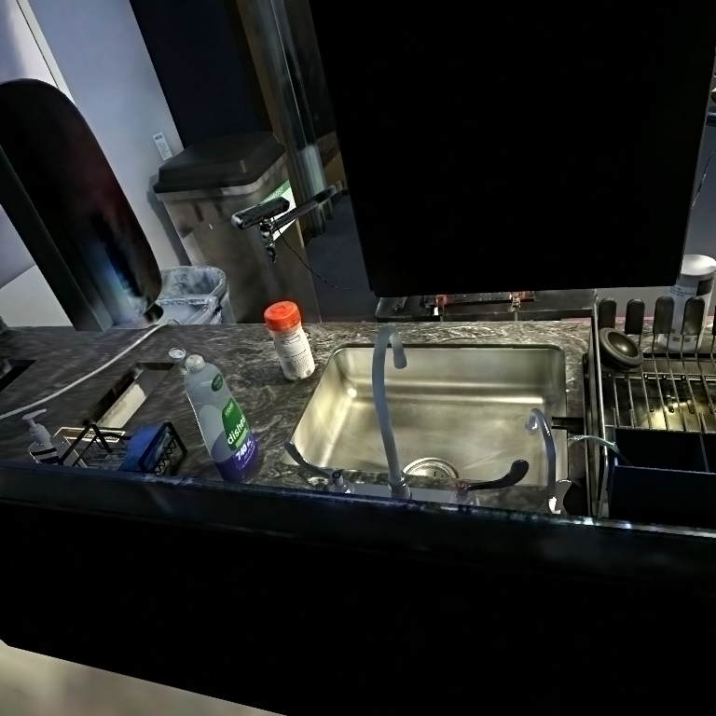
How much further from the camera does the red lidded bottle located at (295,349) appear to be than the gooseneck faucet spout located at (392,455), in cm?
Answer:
It's 36.1 cm deeper.
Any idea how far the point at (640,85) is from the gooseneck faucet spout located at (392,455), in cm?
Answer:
My estimate is 55.7 cm.
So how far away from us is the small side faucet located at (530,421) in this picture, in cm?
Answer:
About 83.0 cm.
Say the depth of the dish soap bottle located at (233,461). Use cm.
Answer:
Estimated at 97.6 cm.
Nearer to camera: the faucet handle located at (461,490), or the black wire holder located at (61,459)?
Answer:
The faucet handle is in front.
